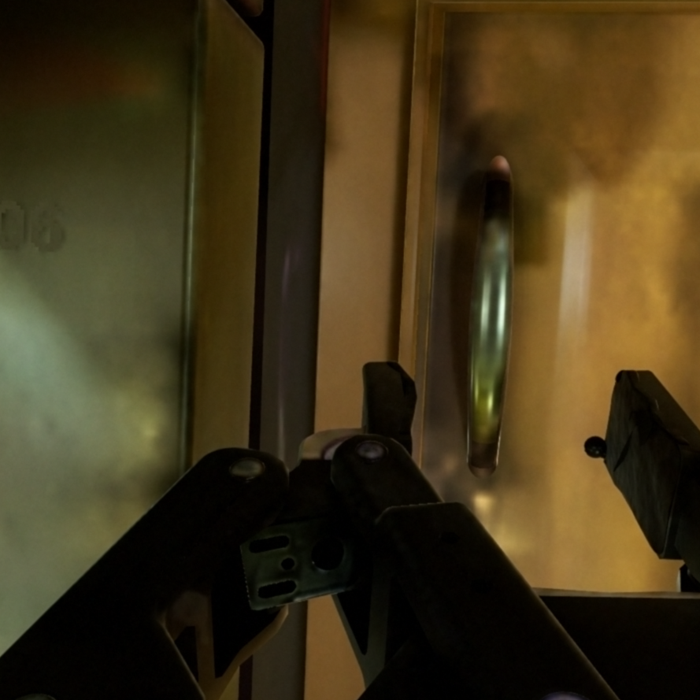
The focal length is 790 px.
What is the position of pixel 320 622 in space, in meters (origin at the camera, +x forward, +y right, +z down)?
(0.263, -0.010, 0.091)

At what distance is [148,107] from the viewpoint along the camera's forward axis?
0.530 feet

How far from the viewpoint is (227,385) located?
0.187 metres

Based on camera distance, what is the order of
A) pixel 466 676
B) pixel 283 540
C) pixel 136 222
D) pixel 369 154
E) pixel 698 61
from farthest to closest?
pixel 369 154 > pixel 698 61 > pixel 136 222 > pixel 283 540 > pixel 466 676

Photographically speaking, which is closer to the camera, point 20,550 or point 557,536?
point 20,550

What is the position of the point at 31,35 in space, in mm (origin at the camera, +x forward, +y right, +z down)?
(165, -65, -64)

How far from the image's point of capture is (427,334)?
0.226m

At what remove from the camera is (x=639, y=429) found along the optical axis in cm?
14.7

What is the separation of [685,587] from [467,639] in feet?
0.220

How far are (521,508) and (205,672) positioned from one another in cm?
14.1

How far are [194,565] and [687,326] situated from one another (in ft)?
0.555

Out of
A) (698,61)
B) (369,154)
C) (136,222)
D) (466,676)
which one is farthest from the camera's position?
(369,154)

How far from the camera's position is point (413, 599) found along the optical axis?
0.287 feet

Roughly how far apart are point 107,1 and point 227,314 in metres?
0.069

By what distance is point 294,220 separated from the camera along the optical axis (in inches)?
9.42

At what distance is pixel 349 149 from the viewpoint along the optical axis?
0.251 m

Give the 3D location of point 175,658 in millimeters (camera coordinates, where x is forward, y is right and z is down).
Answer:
(79, -17, 31)

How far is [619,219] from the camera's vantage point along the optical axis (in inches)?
8.58

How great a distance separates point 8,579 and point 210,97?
112 mm

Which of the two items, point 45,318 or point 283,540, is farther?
point 45,318

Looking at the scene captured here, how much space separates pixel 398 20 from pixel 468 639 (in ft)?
0.701

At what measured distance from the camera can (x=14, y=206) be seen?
6.58 inches
